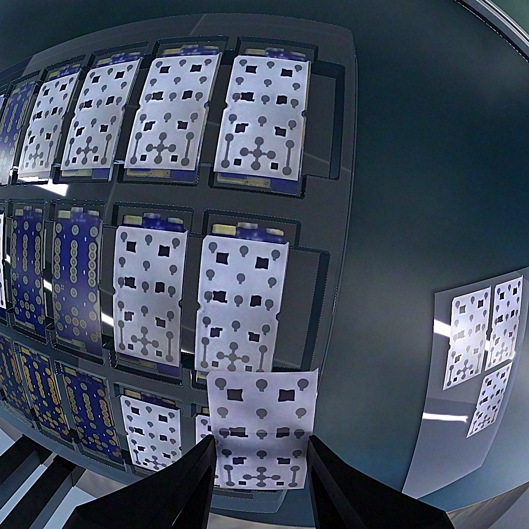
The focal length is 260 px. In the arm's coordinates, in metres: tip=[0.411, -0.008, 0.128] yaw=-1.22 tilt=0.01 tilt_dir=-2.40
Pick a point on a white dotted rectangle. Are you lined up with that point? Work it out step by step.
White dotted rectangle: at (146, 435)
Where the gripper would land: (261, 398)
Gap right in the image: about -0.084 m
Gap up in the image: about -0.047 m
Image right, in the arm's axes = (cos(yaw), sin(yaw)) = (cos(-1.22), sin(-1.22)) = (0.344, -0.939)
Image up, in the arm's axes = (-sin(yaw), cos(yaw)) = (0.939, 0.344)
Move = gap right * image right + gap up * image up = -0.084 * (0.344, -0.939) + (-0.047) * (0.939, 0.344) = (-0.073, 0.063) m
New position = tip + move = (0.411, -0.008) + (-0.073, 0.063) = (0.338, 0.055) m
Length of the move = sqrt((-0.073)^2 + 0.063^2) = 0.096 m
Lined up (within 0.02 m)? 0.096 >= 0.02, so no
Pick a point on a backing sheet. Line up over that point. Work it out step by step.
Backing sheet: at (446, 435)
Where the gripper would land: (261, 398)
Gap right in the image: about 0.169 m
Gap up in the image: about -0.079 m
Image right, in the arm's axes = (cos(yaw), sin(yaw)) = (cos(-1.22), sin(-1.22)) = (0.344, -0.939)
Image up, in the arm's axes = (-sin(yaw), cos(yaw)) = (0.939, 0.344)
Move = gap right * image right + gap up * image up = 0.169 * (0.344, -0.939) + (-0.079) * (0.939, 0.344) = (-0.016, -0.186) m
New position = tip + move = (0.411, -0.008) + (-0.016, -0.186) = (0.395, -0.194) m
Length of the move = sqrt((-0.016)^2 + (-0.186)^2) = 0.187 m
Lined up before the move (within 0.02 m)? 0.187 >= 0.02, so no
